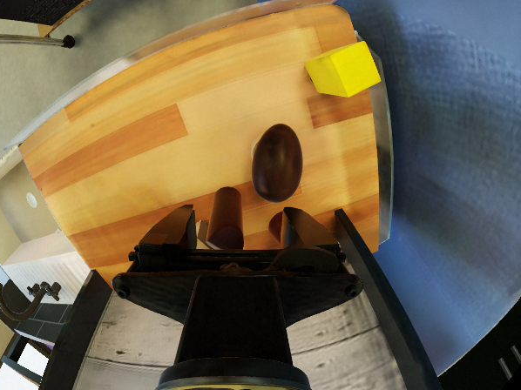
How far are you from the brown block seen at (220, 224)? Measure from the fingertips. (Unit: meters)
0.023 m
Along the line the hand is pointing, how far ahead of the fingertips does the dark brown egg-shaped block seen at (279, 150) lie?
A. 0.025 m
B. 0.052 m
A
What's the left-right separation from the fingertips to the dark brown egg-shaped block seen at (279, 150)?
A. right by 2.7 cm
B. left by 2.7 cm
A
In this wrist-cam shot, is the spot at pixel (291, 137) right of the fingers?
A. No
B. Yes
B
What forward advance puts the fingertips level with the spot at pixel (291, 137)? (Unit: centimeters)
2.9 cm
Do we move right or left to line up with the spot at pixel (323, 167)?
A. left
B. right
B
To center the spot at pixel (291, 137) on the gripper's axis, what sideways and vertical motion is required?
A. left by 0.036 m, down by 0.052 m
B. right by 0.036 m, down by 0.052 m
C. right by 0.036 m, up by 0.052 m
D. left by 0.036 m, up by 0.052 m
C
